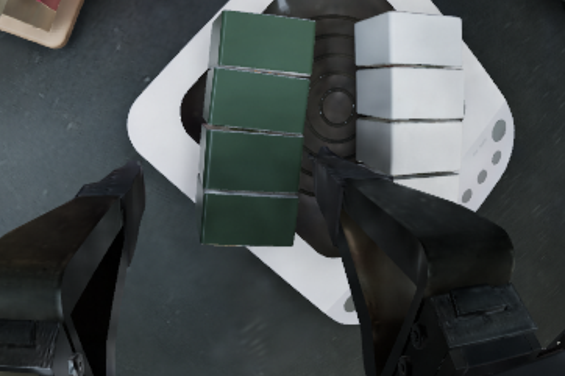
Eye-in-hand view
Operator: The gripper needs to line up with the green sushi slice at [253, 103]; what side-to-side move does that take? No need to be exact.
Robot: 1 cm to the right
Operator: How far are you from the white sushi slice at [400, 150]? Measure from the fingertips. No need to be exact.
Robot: 7 cm
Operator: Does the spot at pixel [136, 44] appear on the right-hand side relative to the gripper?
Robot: no
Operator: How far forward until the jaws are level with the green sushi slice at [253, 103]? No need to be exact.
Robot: 2 cm
